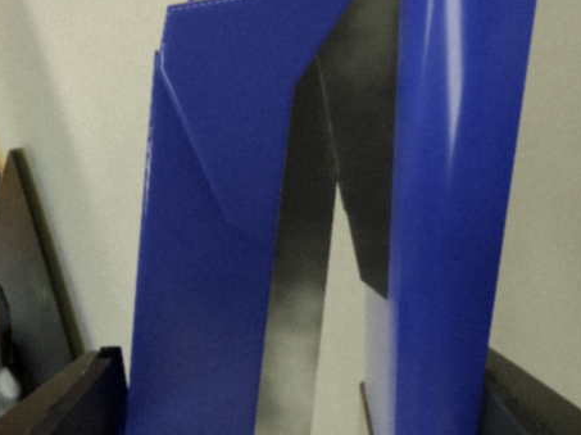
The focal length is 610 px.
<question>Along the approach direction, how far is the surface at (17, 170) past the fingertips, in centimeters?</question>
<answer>31.6</answer>
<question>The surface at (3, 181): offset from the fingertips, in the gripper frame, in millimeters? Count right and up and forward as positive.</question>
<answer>-208, -140, 341</answer>
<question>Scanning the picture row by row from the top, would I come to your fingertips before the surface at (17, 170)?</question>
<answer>No.</answer>
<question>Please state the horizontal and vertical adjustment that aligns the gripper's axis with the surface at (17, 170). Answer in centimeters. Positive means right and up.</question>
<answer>-18.4, -11.8</answer>
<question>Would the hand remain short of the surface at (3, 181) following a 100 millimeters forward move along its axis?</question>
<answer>Yes.</answer>
